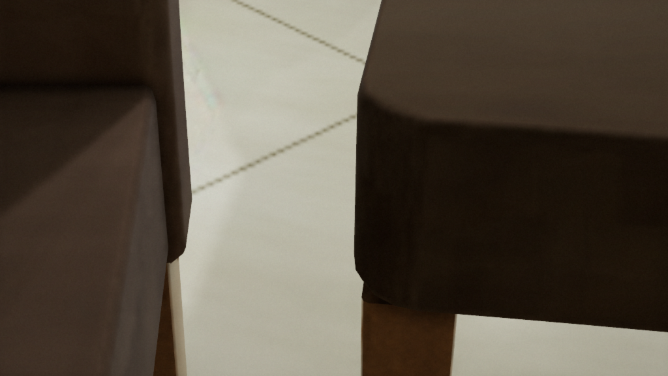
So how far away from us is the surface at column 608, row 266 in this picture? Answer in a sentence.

The surface at column 608, row 266 is at a depth of 410 millimetres.

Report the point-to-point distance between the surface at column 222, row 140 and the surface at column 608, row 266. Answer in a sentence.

distance from the surface at column 222, row 140 to the surface at column 608, row 266 is roughly 944 millimetres

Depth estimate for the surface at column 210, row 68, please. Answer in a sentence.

From the lens, the surface at column 210, row 68 is about 1464 millimetres away.

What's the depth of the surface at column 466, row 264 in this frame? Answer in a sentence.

The surface at column 466, row 264 is at a depth of 416 millimetres.

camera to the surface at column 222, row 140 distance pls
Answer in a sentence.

The range from the camera to the surface at column 222, row 140 is 1329 millimetres.

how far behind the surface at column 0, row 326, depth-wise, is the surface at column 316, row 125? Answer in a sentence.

The surface at column 316, row 125 sits deeper in the scene than the surface at column 0, row 326, by 1040 millimetres.

